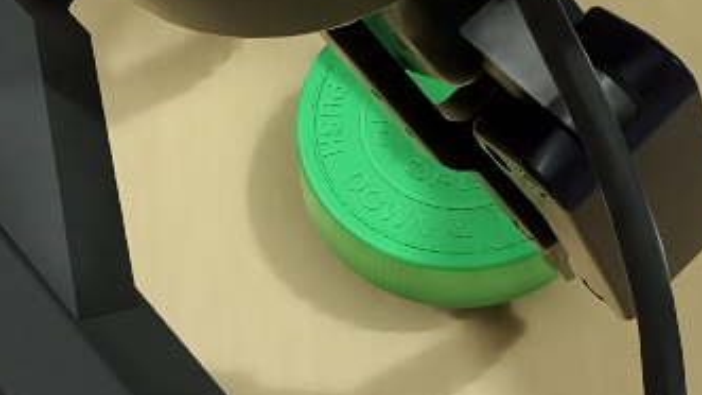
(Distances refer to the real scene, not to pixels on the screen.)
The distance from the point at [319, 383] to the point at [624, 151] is 185 millimeters.
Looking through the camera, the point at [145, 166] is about 414 millimeters away.
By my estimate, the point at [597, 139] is 212 millimeters from the camera.
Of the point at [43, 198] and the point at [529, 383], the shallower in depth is the point at [43, 198].
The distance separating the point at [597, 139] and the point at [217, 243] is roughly 201 millimeters.
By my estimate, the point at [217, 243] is 404 millimeters from the camera.
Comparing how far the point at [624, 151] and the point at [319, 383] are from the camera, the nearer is the point at [624, 151].
